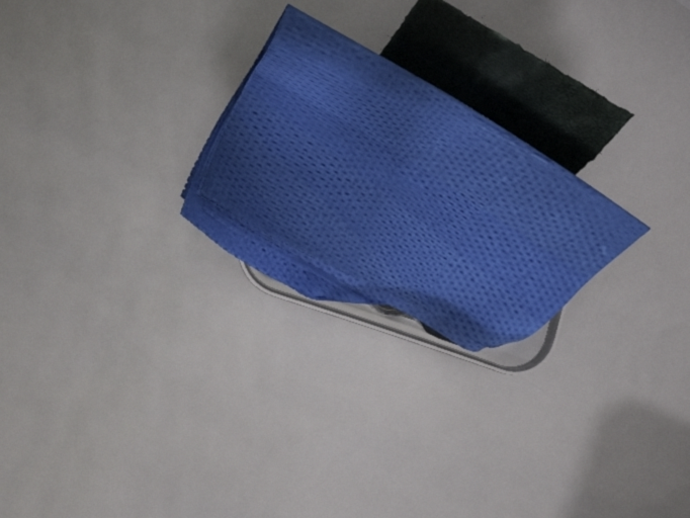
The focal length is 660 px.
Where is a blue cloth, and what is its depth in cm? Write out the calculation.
Pixel: (326, 181)
Opposite edges: (224, 109), (566, 304)
Size in pixels = sqrt((566 - 224)^2 + (304 - 109)^2) = 394 px
Physical size: about 19.6 cm
Depth = focal length * physical size / size in pixels = 660 * 19.6 / 394 = 32.8 cm
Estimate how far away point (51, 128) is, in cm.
35.4
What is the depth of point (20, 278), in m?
0.34
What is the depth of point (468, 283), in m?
0.34
